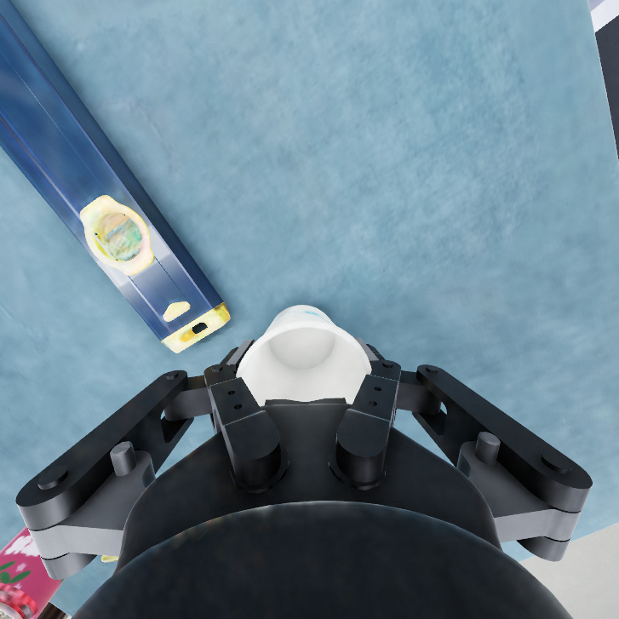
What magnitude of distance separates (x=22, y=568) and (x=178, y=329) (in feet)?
0.659

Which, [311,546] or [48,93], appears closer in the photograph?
[311,546]

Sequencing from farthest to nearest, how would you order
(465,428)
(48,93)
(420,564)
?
(48,93), (465,428), (420,564)

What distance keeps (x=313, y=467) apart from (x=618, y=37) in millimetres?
415

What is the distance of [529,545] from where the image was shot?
5.9 centimetres

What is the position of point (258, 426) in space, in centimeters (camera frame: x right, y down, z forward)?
(-1.4, 3.2, 6.0)

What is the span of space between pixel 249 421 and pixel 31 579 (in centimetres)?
25.4

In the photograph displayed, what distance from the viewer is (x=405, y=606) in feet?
0.059

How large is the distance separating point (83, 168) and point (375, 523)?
0.685 feet

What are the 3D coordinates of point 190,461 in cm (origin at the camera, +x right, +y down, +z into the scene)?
(-3.2, 4.1, 5.9)

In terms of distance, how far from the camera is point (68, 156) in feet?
0.423

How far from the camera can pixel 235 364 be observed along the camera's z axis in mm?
112

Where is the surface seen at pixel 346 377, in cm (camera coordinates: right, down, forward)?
(2.3, 4.3, 14.1)

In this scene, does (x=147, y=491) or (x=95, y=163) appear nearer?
(x=147, y=491)

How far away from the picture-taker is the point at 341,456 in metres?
0.055

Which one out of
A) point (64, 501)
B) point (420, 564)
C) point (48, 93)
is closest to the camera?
point (420, 564)

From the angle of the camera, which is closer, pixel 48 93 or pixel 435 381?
pixel 435 381

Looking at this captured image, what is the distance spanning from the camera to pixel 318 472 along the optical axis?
5.6 centimetres

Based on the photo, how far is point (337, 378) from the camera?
6.03 inches

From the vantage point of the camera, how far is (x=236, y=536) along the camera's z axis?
22mm

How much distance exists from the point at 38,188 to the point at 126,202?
52 mm

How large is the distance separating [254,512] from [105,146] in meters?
0.209

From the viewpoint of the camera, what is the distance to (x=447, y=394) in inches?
3.40
